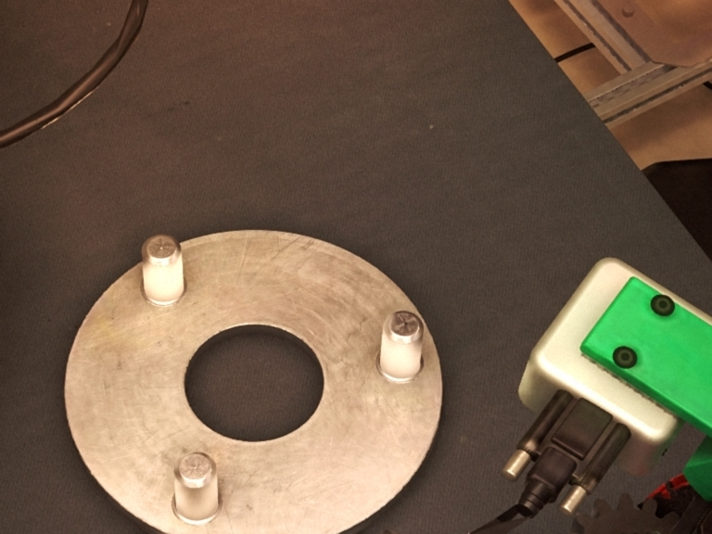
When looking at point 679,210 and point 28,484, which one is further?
point 679,210

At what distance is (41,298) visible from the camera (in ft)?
2.537

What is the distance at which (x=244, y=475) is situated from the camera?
2.372ft

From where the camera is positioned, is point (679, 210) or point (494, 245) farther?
point (679, 210)

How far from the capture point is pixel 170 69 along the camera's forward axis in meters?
0.841

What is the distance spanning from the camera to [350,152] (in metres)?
0.819

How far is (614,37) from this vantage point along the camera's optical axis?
1896 millimetres

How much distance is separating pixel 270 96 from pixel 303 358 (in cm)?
12.7

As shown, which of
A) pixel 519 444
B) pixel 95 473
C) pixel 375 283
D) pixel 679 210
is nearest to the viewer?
pixel 519 444

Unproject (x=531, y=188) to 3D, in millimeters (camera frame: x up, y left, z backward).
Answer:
(31, -70, -812)

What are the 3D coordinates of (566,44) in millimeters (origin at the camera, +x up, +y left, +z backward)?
(224, -212, -2056)

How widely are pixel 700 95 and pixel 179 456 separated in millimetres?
1379

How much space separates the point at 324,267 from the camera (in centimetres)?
77.6

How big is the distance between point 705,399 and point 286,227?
0.985 feet

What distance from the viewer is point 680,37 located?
206.7cm

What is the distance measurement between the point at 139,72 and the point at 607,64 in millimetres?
1256

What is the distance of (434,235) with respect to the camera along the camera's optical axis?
797 millimetres
